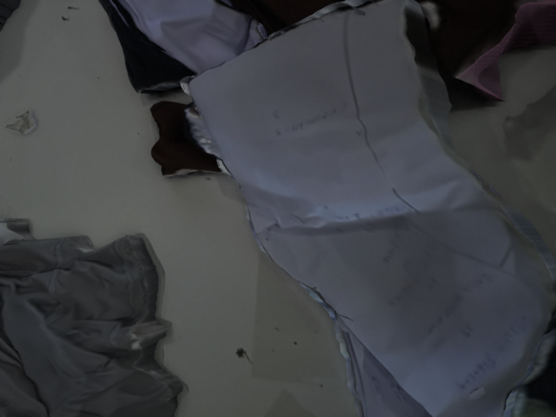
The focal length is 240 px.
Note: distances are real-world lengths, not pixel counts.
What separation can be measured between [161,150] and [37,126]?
169 mm

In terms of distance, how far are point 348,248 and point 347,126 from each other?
0.350 feet

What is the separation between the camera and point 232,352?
266 millimetres

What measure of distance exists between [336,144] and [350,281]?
4.99 inches

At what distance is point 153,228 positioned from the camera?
0.875 ft

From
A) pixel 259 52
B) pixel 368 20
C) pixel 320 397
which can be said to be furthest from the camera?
pixel 320 397

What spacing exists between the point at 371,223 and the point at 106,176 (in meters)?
0.286

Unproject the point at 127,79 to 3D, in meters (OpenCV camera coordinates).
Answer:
(-0.166, -0.143, 0.260)

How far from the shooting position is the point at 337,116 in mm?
183

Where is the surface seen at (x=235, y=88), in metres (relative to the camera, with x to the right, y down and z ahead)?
(-0.035, -0.101, 0.199)

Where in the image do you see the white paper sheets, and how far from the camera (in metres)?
(467, 307), 0.210 metres

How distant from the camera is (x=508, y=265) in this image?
0.199 m

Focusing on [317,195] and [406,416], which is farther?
[406,416]

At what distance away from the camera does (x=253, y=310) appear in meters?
0.262

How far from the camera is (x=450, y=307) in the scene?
0.697 feet

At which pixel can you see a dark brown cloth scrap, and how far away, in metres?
(174, 149), 0.238 metres

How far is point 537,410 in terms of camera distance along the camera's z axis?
19.0cm

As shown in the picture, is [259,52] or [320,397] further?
[320,397]

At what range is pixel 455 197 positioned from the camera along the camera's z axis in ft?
0.567
